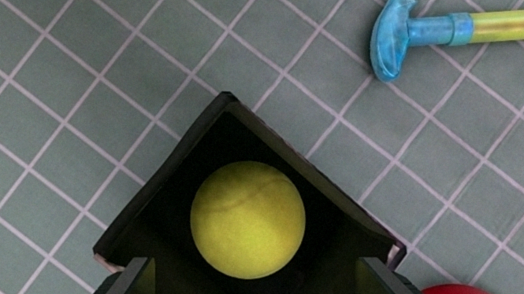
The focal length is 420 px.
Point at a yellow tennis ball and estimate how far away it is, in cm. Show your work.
Location: (243, 211)
Endpoints: (247, 161), (247, 279)
Apparent size = 279 - 161 = 118 px
Actual size: about 6.4 cm
Distance = focal length * actual size / apparent size = 420 * 6.4 / 118 = 22.8 cm
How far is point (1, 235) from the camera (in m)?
0.285
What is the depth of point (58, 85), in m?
0.285
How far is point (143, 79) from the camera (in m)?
0.285
